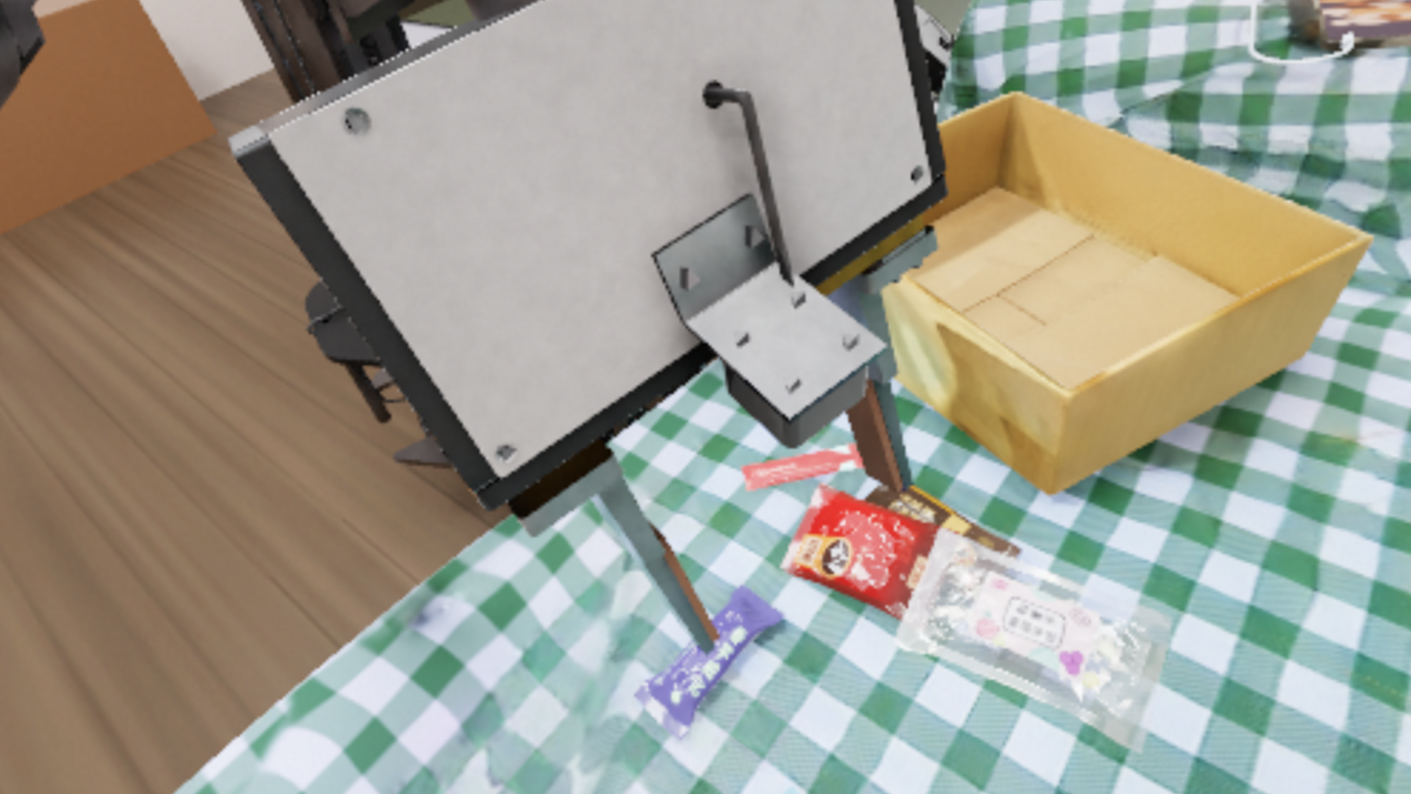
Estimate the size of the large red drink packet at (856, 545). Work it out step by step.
True size ≈ 9.3 cm
Edges: (800, 522), (922, 573)
Apparent size = √((922 - 800)² + (573 - 522)²) = 132 px
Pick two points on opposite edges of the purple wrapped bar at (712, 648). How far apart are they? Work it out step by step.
True size ≈ 10.5 cm
Edges: (657, 716), (756, 596)
Apparent size = √((756 - 657)² + (716 - 596)²) = 156 px
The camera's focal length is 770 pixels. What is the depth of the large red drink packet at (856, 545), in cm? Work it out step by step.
Distance = focal length · true size / apparent size = 770 · 9.3 / 132 = 54.3 cm
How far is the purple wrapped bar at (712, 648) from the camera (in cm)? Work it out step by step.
Distance = focal length · true size / apparent size = 770 · 10.5 / 156 = 51.8 cm
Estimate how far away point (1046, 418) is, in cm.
51.4
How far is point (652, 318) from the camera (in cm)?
16.7
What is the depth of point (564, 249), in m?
0.15
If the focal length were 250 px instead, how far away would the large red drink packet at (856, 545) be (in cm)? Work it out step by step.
Distance = focal length · true size / apparent size = 250 · 9.3 / 132 = 17.6 cm
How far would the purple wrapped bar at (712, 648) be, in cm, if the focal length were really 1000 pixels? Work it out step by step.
Distance = focal length · true size / apparent size = 1000 · 10.5 / 156 = 67.3 cm
